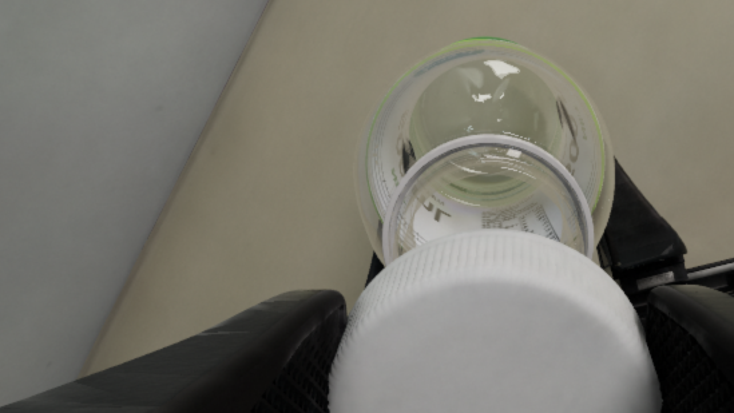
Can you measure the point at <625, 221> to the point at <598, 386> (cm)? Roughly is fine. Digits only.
16

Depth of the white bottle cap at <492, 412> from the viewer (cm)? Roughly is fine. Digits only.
8

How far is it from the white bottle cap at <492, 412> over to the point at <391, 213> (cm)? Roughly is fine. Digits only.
6

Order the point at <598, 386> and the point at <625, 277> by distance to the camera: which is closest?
point at <598, 386>

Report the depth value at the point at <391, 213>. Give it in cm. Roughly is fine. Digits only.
14

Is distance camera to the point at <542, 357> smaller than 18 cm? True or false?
True

